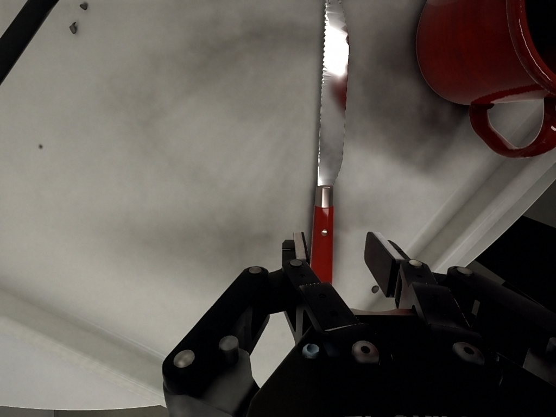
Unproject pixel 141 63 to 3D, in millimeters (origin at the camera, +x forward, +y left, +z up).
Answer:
(167, 85, 90)

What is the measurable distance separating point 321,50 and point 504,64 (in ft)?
0.310

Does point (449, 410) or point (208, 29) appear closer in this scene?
point (449, 410)

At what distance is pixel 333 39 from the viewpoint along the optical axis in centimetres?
16.0

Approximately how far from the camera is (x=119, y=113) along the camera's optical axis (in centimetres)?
17.6

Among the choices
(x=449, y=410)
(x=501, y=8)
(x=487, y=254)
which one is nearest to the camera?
(x=449, y=410)

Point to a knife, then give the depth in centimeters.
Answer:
(319, 266), 19.6 centimeters

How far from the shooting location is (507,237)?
30.2 cm

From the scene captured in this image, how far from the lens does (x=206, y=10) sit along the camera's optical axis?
0.521 feet

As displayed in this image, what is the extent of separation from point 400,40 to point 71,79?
206mm

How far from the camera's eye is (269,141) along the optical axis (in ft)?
0.594

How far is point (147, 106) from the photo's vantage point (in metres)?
0.175

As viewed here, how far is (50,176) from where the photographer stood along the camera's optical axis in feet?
0.617

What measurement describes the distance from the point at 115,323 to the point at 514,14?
0.301m

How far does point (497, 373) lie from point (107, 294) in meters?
0.245

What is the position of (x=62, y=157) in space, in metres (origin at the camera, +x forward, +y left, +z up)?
(0.184, 0.148, 0.035)

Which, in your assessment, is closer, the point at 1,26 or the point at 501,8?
the point at 501,8

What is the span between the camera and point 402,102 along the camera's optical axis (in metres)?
0.174
